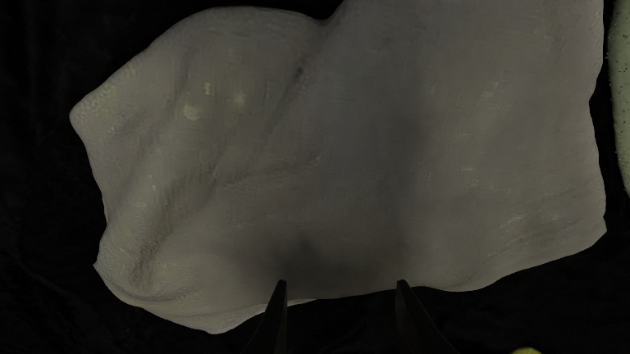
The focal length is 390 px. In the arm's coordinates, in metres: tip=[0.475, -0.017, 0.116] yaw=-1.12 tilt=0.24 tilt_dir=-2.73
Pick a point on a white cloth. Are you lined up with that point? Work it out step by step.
White cloth: at (259, 152)
Spot straight below the gripper: (337, 220)
Gap right in the image ≈ -0.033 m
Gap up in the image ≈ 0.034 m
Image right, in the arm's axes = (cos(yaw), sin(yaw)) = (cos(-1.12), sin(-1.12)) = (0.436, -0.900)
Image up, in the arm's axes = (-sin(yaw), cos(yaw)) = (0.900, 0.436)
Move = gap right × image right + gap up × image up = -0.033 × (0.436, -0.900) + 0.034 × (0.900, 0.436) = (0.016, 0.045) m
Goal = tip + move = (0.475, -0.017) + (0.016, 0.045) = (0.491, 0.028) m
Length of the move = √(0.016² + 0.045²) = 0.048 m
Lined up (within 0.02 m)? 0.048 ≥ 0.02, so no
